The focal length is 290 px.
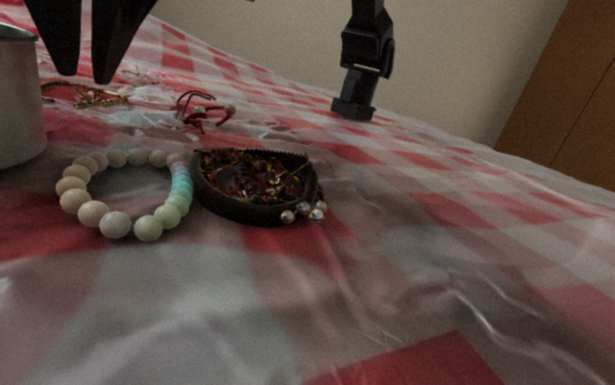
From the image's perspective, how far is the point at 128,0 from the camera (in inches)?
6.93

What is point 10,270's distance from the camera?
7.8 cm

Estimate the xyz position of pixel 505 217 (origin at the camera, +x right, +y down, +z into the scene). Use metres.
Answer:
(0.156, 0.019, 0.229)

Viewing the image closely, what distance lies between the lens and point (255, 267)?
0.343ft

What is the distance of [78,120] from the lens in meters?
0.189

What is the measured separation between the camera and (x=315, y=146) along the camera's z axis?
286 millimetres

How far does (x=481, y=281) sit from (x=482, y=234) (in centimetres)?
6.3

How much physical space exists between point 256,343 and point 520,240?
0.192 meters

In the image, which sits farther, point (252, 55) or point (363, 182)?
point (252, 55)

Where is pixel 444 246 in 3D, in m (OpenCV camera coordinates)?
(0.073, 0.029, 0.154)

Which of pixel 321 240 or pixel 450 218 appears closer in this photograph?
pixel 321 240

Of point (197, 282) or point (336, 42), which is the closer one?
point (197, 282)

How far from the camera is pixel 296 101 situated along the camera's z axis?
61.6cm

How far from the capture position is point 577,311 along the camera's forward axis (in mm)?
128

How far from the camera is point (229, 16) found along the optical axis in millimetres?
1596

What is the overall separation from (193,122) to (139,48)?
1.536 feet

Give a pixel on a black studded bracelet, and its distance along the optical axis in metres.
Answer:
(245, 212), 0.126 metres

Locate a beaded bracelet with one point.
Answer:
(114, 222)

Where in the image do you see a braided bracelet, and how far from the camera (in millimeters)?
(102, 103), 232 millimeters

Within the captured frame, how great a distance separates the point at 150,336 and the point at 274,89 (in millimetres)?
688
